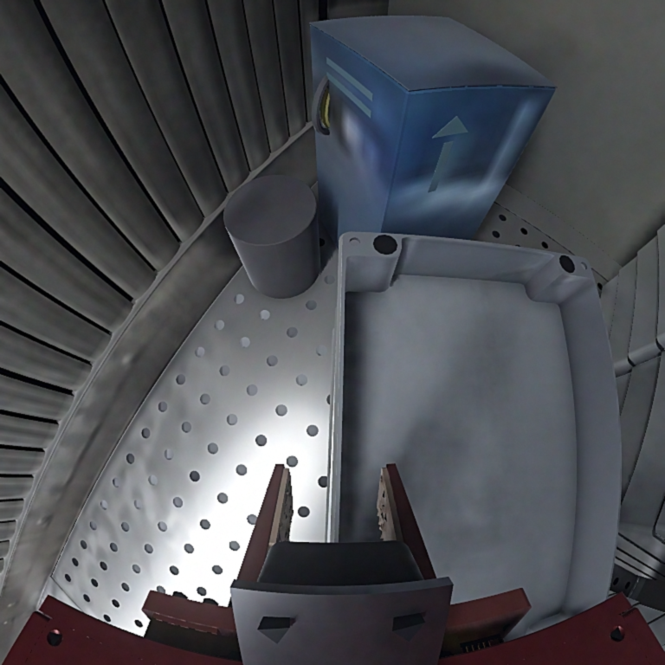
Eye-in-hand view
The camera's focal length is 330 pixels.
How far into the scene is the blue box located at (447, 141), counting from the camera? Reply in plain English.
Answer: From the lens, the blue box located at (447, 141) is about 160 mm away.
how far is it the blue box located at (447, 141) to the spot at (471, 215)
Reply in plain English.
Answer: A straight line from the blue box located at (447, 141) to the spot at (471, 215) would be 117 mm long.
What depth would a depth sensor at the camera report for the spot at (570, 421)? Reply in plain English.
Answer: From the look of it, the spot at (570, 421) is 166 mm from the camera.
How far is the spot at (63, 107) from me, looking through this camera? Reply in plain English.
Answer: From the viewpoint of this photo, the spot at (63, 107) is 97 mm away.
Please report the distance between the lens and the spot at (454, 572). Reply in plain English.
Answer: In camera coordinates, the spot at (454, 572) has a depth of 140 mm.
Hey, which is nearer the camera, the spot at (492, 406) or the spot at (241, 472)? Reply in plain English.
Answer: Of the spot at (241, 472) and the spot at (492, 406), the one nearer the lens is the spot at (492, 406).
